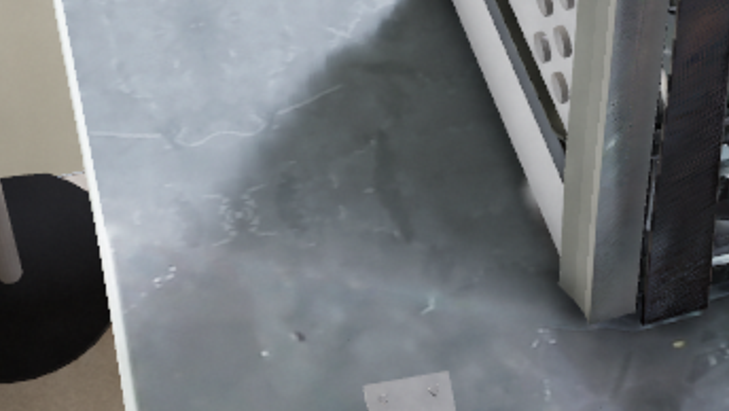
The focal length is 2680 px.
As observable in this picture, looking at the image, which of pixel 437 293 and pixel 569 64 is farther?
pixel 437 293

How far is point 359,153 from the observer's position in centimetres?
101.7

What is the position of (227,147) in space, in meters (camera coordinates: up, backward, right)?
(0.022, -1.020, -0.052)

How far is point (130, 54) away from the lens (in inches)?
41.11

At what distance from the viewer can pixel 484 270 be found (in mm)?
988

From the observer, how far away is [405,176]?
1.010 meters

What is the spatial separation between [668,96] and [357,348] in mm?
178

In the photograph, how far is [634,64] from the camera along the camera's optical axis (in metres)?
0.839

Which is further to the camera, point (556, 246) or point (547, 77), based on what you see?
point (556, 246)

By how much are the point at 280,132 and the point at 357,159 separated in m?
0.032

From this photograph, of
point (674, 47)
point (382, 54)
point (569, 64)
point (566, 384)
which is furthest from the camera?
point (382, 54)

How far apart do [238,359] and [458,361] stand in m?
0.080

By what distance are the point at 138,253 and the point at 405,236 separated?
99mm

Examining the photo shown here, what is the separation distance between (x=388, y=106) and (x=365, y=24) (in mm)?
40

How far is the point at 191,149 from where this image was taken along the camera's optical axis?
1020mm

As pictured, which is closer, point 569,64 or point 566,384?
point 569,64

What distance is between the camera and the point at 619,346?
0.969 metres

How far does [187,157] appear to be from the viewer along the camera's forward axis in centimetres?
101.8

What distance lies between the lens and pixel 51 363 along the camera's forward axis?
5.933 ft

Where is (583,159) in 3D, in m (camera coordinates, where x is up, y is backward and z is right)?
(0.015, -0.900, 0.073)

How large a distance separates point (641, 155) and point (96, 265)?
997 mm

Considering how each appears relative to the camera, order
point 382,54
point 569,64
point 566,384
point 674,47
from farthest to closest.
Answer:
point 382,54, point 566,384, point 569,64, point 674,47

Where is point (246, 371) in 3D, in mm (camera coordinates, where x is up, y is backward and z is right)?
(-60, -968, -42)
